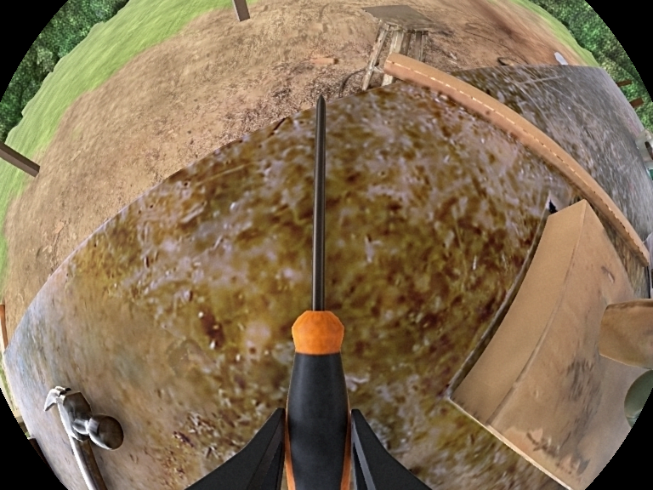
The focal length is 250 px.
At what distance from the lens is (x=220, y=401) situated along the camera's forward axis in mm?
116

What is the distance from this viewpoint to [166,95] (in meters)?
1.147

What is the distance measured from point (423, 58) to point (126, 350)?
1.228 metres

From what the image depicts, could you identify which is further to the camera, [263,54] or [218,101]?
[263,54]

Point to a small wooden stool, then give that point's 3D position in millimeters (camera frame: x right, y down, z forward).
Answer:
(391, 19), at (253, -874, 646)

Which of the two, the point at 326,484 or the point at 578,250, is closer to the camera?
the point at 326,484

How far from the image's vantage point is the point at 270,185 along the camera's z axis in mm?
143

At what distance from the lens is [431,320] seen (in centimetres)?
12.5

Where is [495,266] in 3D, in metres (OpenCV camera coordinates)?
(0.108, 0.014, 0.131)

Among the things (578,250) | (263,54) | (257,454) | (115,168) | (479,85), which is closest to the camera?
(257,454)

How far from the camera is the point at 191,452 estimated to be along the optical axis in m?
0.106

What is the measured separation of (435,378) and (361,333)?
5.4cm

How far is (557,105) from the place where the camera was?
168 mm

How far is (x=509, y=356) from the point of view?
0.094 metres

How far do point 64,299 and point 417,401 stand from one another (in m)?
0.295

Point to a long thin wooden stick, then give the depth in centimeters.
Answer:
(428, 78), 14.8 centimeters

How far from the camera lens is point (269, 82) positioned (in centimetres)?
112.4

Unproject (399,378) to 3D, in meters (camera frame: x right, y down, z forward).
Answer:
(0.040, 0.074, 0.119)

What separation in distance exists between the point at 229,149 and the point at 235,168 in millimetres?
18
